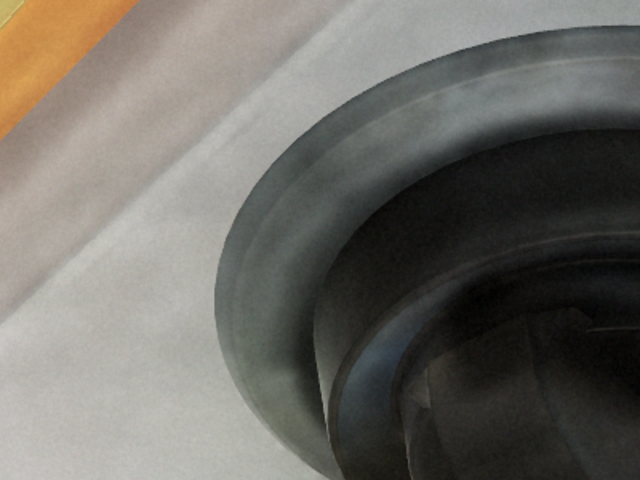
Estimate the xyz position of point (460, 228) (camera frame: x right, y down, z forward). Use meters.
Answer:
(0.010, -0.001, 0.151)

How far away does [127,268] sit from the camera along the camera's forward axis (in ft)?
0.546

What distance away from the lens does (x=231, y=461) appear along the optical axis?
0.605 feet

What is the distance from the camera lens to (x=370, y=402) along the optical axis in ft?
0.534

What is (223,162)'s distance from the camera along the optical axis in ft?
0.518

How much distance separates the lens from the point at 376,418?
16.5 centimetres

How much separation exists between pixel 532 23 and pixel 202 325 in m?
0.041

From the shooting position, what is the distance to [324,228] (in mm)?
160

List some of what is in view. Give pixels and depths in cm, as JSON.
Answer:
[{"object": "stove knob", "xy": [573, 341], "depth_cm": 14.9}]

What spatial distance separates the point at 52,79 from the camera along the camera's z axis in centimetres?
17.2

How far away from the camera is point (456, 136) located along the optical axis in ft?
0.503

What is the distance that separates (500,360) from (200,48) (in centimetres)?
3.4

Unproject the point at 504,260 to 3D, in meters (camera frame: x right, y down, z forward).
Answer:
(0.013, 0.001, 0.149)
